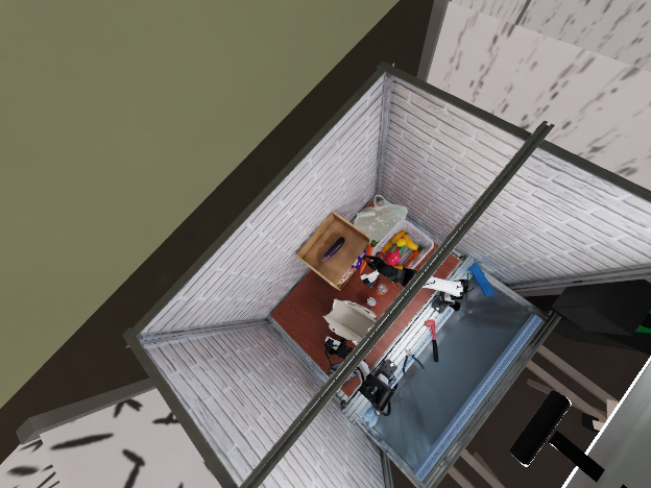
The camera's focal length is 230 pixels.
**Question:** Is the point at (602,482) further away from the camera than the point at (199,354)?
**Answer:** No

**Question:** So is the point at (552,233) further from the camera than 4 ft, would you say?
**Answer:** No

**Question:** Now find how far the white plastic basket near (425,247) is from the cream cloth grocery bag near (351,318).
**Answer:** Approx. 2.2 ft

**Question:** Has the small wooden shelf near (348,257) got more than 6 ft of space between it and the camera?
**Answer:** No

